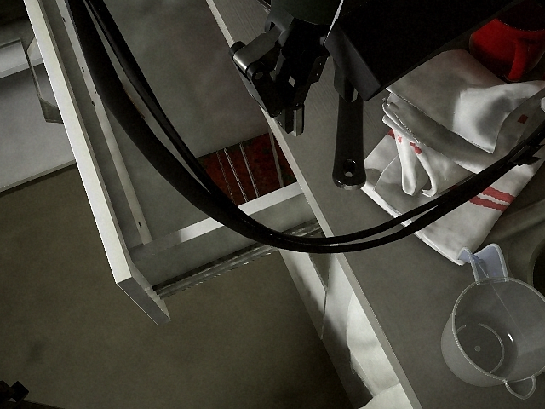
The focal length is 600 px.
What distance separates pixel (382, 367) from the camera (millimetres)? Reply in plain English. Roughly 737 mm from the viewpoint.
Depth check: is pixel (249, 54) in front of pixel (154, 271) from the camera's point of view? yes
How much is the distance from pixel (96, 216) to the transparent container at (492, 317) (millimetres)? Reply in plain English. Close to 424 mm.
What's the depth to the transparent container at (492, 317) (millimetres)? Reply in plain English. I'd estimate 544 mm.
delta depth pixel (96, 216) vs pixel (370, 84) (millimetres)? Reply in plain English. My estimate is 402 mm.
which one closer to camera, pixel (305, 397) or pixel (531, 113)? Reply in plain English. The nearer one is pixel (531, 113).
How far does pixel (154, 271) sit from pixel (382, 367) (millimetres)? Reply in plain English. Close to 304 mm.
